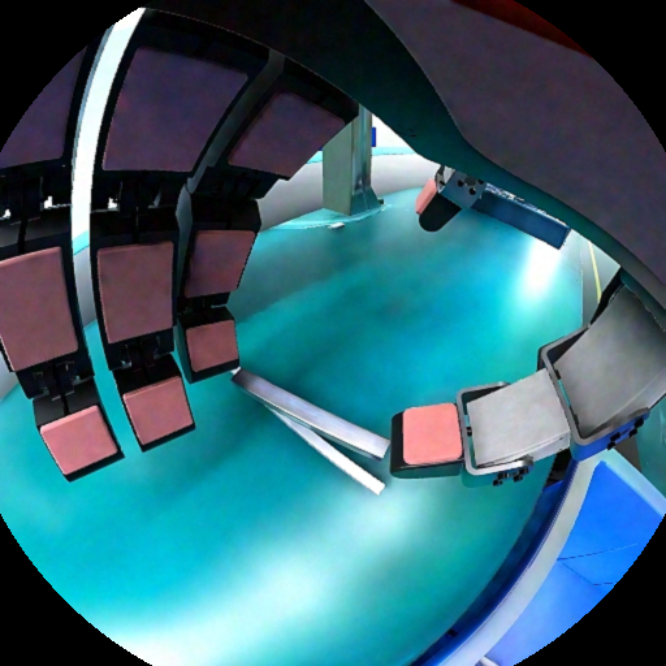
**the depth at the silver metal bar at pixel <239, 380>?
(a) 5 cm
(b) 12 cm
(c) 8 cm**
(b)

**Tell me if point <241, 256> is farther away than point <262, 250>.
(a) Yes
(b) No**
(b)

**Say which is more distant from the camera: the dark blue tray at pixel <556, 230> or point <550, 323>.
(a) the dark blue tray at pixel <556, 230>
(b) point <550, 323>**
(a)

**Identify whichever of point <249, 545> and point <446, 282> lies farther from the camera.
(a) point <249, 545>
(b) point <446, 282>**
(b)

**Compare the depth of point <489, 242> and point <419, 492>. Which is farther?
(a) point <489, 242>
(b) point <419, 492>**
(a)

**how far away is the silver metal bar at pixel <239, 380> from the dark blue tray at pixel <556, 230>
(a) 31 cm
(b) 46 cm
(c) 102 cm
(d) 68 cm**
(b)

